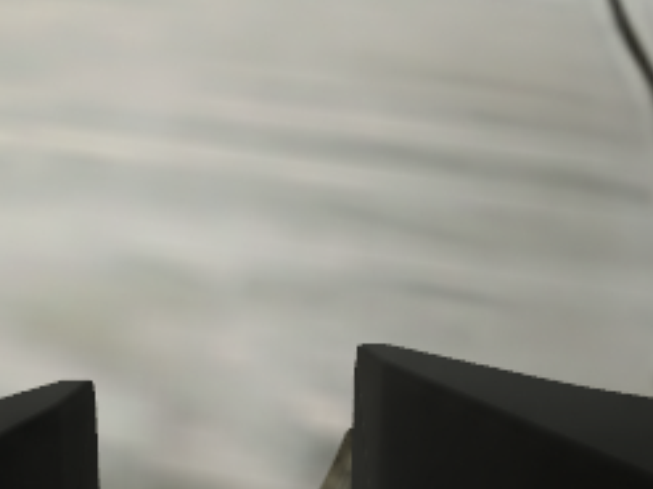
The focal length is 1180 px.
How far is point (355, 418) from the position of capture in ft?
0.29

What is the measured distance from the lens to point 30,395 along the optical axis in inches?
2.97

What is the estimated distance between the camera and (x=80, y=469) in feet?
0.26

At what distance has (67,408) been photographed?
2.90 inches

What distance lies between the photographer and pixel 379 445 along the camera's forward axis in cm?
7.3

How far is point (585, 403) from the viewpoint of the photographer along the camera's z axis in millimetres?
49

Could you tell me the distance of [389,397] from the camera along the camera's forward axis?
0.224 feet
